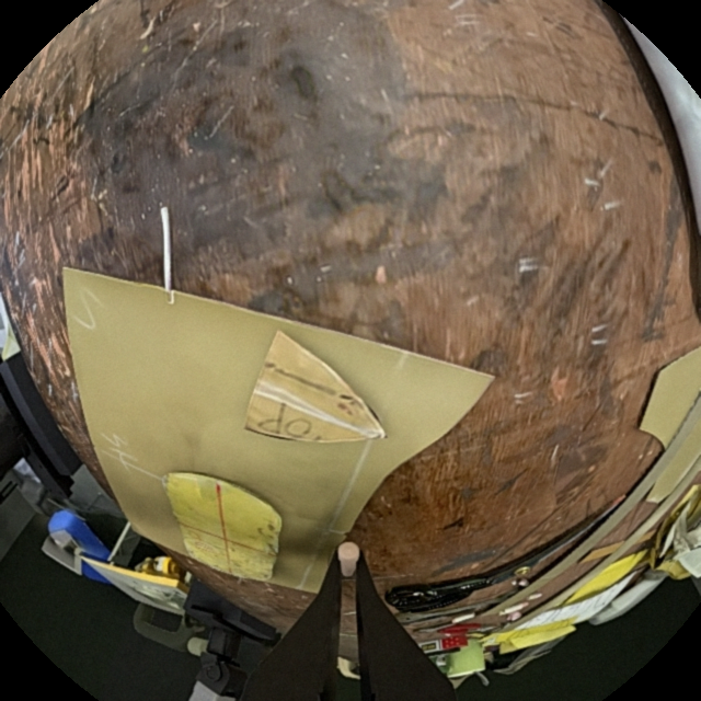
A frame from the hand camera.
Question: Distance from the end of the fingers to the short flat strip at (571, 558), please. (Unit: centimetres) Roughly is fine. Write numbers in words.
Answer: thirty centimetres

